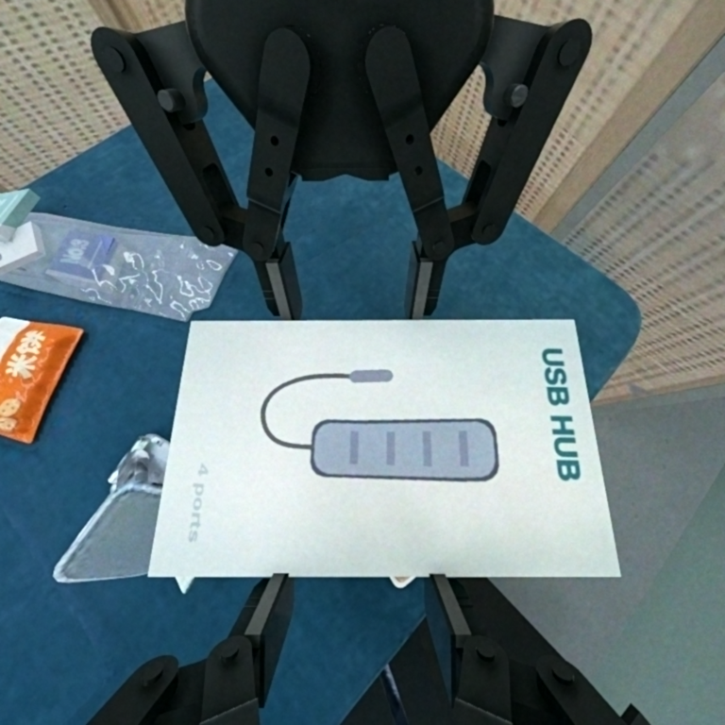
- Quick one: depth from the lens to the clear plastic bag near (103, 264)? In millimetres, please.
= 320
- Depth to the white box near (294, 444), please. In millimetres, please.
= 131
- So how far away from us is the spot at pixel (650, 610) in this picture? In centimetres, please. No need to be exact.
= 87
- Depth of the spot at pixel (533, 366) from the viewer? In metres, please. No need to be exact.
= 0.14
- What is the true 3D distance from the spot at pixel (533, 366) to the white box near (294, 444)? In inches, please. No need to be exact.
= 5
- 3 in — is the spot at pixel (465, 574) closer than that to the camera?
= nope
